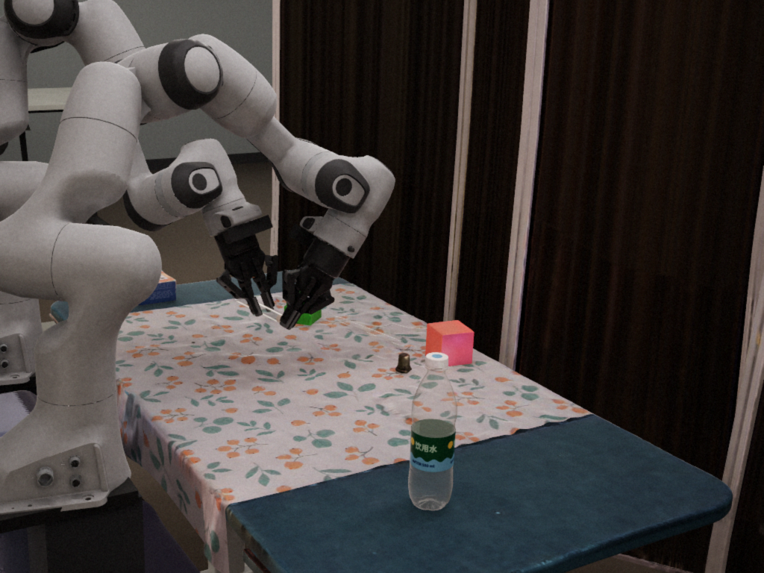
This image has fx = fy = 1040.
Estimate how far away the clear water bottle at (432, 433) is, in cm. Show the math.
Actual size ≈ 20.7 cm
Edges: (429, 510), (436, 371)
Apparent size = √((436 − 429)² + (510 − 371)²) = 139 px
Depth = focal length × actual size ÷ apparent size = 1040 × 20.7 ÷ 139 = 154.9 cm
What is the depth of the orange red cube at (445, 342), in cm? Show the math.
Actual size ≈ 9.7 cm
Edges: (426, 341), (472, 344)
Apparent size = √((472 − 426)² + (344 − 341)²) = 46 px
Depth = focal length × actual size ÷ apparent size = 1040 × 9.7 ÷ 46 = 219.3 cm
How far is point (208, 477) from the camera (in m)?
1.58
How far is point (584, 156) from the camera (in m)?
2.15
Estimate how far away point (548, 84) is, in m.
2.14
